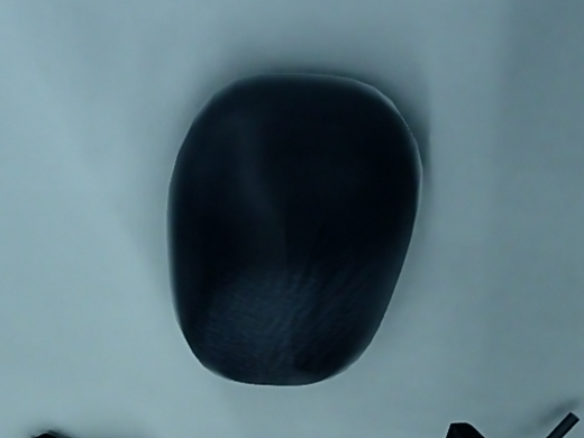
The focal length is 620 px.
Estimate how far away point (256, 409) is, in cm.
23.5
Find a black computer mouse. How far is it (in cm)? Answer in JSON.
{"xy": [308, 203], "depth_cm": 12.4}
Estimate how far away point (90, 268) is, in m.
0.176
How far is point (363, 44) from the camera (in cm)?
12.5
